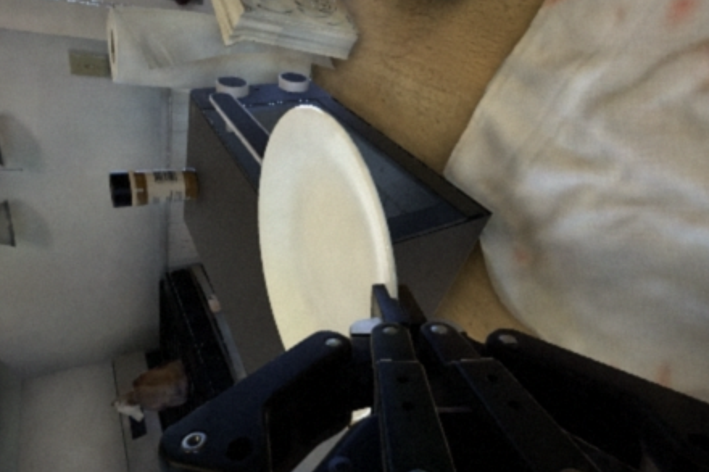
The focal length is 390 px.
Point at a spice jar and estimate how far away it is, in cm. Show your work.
Pixel: (149, 186)
Edges: (132, 188), (197, 184)
Apparent span = √((197 − 132)² + (188 − 184)²) = 65 px
Physical span ≈ 7.8 cm
Depth = focal length × physical span / apparent span = 390 × 7.8 / 65 = 46.8 cm
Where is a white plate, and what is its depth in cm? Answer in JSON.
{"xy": [311, 155], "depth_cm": 22.5}
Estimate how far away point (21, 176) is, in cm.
153.0
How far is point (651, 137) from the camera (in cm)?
26.5
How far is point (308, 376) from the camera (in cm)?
10.2
